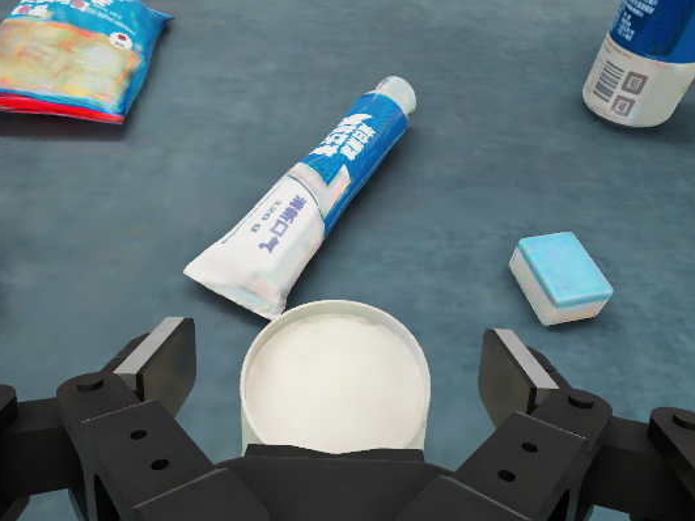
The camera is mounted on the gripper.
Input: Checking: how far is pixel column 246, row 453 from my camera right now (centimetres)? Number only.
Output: 8.4
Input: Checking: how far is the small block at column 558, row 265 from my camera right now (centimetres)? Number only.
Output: 24.7
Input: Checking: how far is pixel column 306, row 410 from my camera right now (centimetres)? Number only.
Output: 13.7
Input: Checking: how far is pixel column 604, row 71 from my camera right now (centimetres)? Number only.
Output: 35.3
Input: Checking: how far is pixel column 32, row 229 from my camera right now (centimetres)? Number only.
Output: 28.0
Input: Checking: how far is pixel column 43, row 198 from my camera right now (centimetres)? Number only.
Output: 29.7
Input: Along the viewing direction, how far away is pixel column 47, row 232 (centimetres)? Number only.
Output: 27.9
